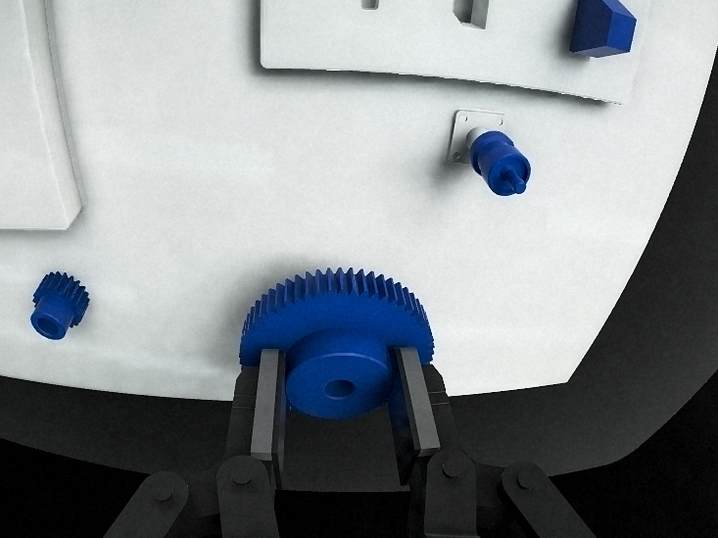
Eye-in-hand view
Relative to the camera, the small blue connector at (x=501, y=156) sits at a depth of 4.3 inches.
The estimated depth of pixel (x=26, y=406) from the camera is 8.5 inches.
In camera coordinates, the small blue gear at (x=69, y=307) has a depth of 5.7 inches.
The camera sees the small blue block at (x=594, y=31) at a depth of 3.7 inches.
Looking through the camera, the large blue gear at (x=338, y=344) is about 4.9 inches away.
